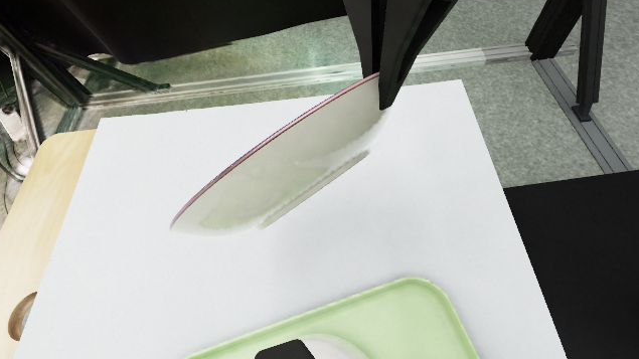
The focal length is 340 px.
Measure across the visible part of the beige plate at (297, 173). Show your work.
Actual span ≈ 12.8 cm
Edges: (190, 236), (379, 103)
Span in the image = √((379 - 190)² + (236 - 103)²) = 231 px
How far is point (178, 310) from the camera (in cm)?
33.8
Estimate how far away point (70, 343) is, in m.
0.33
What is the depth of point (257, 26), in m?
1.52
